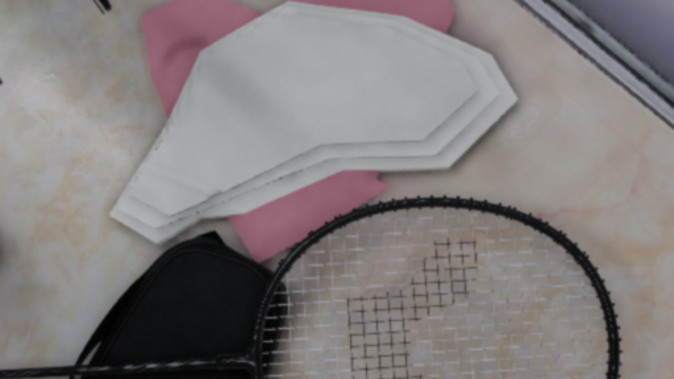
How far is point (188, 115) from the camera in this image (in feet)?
2.325

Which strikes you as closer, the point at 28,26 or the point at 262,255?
the point at 262,255

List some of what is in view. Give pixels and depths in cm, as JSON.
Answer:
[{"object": "white cloth", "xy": [228, 125], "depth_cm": 70.3}]

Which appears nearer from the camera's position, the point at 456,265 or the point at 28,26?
the point at 456,265

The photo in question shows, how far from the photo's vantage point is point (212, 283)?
67.1cm

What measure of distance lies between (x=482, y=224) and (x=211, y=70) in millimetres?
233

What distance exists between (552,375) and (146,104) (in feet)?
1.192

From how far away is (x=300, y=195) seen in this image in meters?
0.698

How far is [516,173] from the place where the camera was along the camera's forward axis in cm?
70.3

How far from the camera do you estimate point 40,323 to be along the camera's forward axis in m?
0.699

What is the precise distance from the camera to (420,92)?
698 millimetres

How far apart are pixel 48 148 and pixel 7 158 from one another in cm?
3.2

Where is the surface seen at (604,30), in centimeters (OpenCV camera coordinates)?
(22.5, -13.3, 78.5)

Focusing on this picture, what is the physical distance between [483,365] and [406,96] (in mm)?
202

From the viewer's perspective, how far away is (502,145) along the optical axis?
70.8 cm

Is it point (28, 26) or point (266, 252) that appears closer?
point (266, 252)

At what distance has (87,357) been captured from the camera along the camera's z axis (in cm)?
69.2

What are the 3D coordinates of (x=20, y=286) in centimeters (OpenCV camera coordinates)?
(-23.3, 7.1, 70.5)
